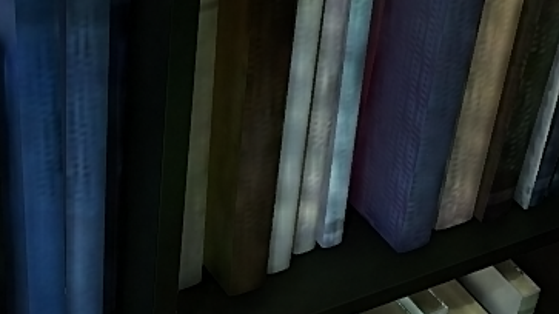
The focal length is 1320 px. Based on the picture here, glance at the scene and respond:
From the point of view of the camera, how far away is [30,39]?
2.034 feet

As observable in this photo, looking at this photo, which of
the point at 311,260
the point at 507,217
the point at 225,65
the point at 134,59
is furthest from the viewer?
the point at 507,217

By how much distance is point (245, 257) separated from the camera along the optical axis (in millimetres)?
813

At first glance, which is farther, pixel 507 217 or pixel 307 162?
pixel 507 217

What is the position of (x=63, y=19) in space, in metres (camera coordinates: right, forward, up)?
(-0.104, 0.636, 0.066)

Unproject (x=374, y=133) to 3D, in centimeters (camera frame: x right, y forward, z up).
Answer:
(6.2, 86.2, 1.6)

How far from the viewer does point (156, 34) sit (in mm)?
643

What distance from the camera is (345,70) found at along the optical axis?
784 mm

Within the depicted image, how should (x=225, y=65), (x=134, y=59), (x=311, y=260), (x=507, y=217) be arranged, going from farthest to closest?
(x=507, y=217), (x=311, y=260), (x=225, y=65), (x=134, y=59)

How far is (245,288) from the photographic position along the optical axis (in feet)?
2.725

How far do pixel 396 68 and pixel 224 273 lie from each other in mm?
167

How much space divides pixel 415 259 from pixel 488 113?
109 millimetres

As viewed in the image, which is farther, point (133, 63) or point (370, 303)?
point (370, 303)

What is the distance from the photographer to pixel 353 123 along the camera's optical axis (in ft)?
2.674

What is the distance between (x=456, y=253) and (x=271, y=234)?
13.6 cm

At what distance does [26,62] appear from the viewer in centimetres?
62.7

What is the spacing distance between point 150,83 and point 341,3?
0.141 meters

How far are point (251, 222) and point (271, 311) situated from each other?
0.063 meters

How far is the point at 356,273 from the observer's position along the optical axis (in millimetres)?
858

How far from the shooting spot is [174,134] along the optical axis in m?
0.670

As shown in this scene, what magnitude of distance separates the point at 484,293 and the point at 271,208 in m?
0.292

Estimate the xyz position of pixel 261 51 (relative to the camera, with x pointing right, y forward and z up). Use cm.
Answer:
(-1.0, 71.9, 5.7)
